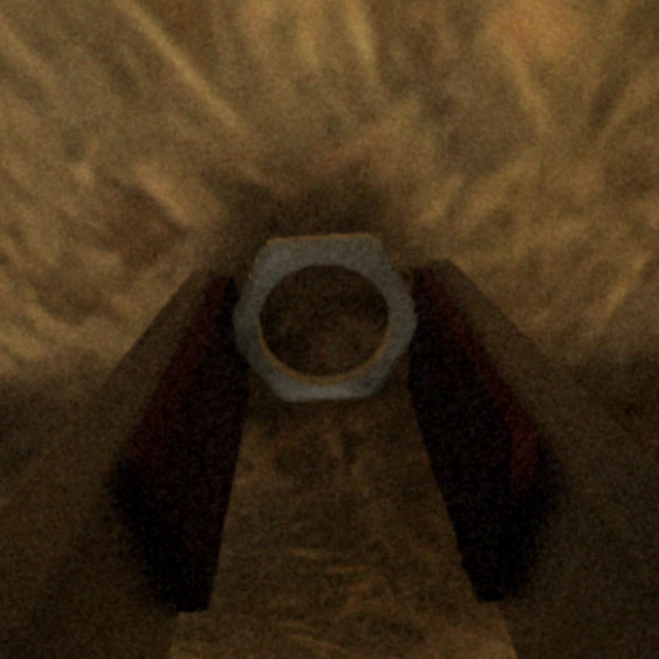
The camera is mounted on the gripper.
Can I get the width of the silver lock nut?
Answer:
2.6cm
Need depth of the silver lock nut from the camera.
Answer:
6.6cm
